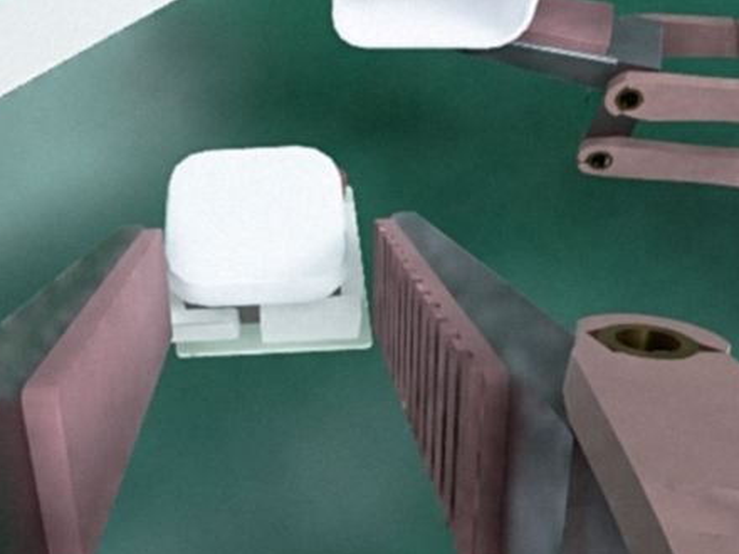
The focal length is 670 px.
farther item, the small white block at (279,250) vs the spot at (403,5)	The spot at (403,5).
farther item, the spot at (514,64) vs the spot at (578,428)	The spot at (514,64).
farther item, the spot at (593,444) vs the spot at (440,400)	The spot at (440,400).
